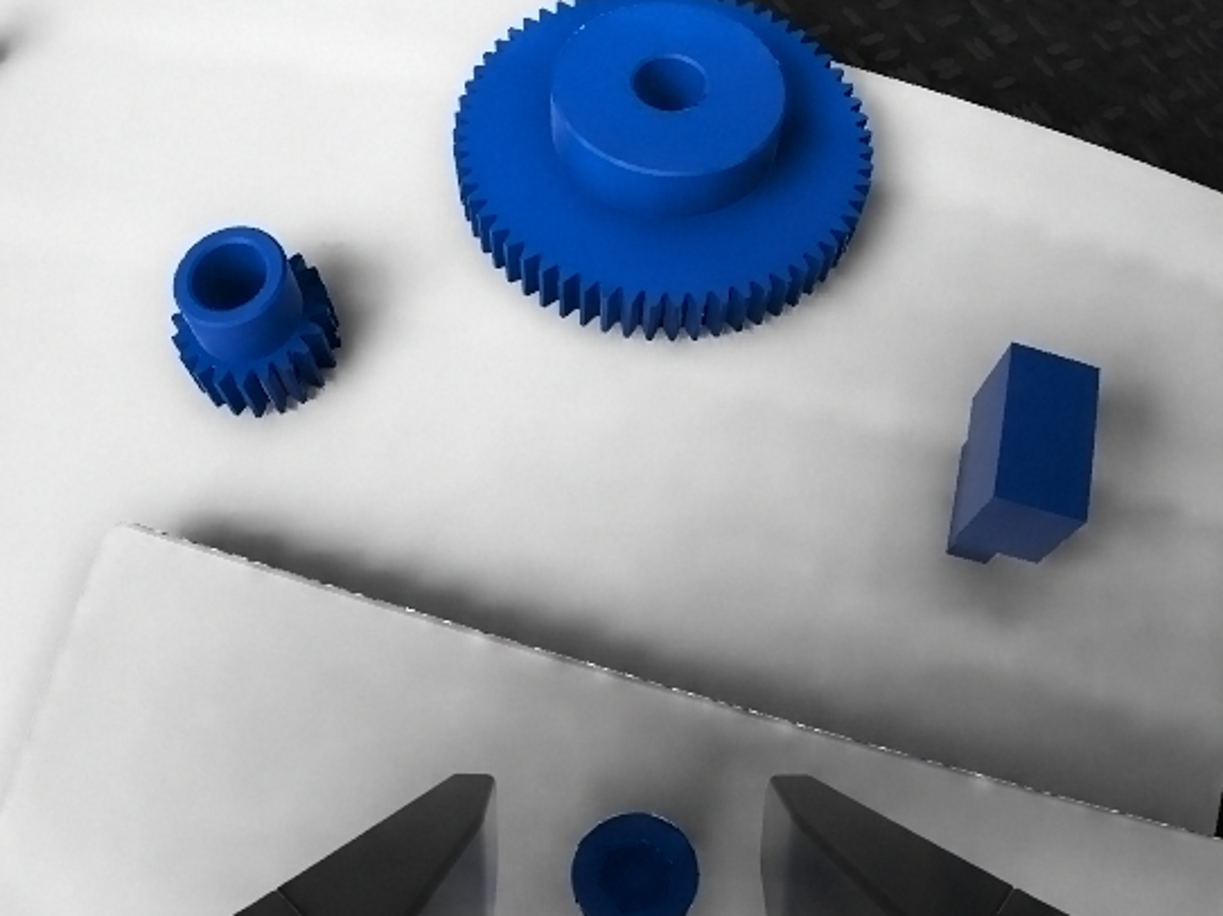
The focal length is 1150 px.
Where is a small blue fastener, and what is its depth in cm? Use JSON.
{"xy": [646, 885], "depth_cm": 11.5}
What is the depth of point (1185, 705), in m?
0.14
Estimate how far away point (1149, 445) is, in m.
0.16
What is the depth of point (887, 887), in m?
0.08
